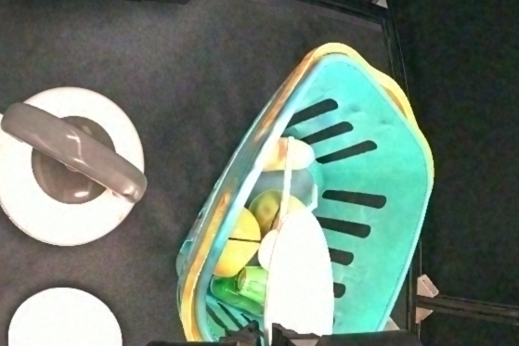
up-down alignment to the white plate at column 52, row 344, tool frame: down by 67 mm
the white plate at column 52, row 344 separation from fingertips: 222 mm
